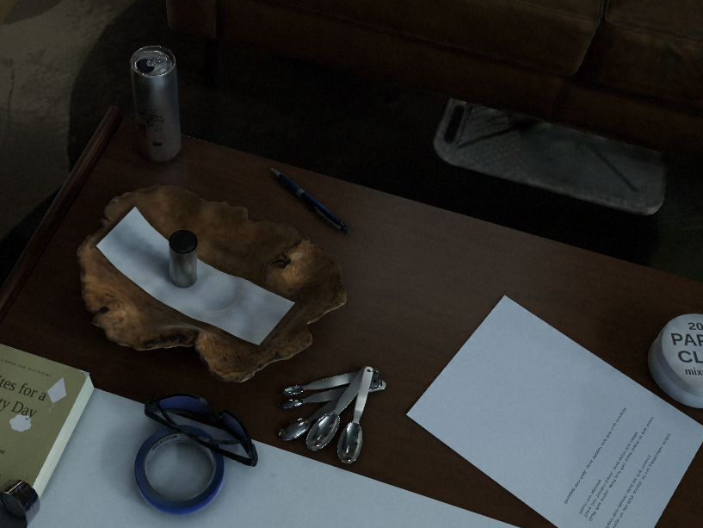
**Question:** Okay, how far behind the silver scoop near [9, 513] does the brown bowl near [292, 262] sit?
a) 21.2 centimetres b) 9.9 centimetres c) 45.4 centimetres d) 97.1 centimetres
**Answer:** a)

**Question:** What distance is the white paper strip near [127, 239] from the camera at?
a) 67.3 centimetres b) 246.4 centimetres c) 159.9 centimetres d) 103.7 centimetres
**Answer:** d)

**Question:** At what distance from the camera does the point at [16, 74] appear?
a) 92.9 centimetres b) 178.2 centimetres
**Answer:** b)

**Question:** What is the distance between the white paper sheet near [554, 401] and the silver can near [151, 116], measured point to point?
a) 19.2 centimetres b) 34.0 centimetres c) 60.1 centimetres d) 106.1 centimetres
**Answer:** c)

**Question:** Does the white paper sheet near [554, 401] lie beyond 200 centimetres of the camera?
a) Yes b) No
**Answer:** b)

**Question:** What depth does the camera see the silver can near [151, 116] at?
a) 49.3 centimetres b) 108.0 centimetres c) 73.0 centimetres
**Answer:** b)

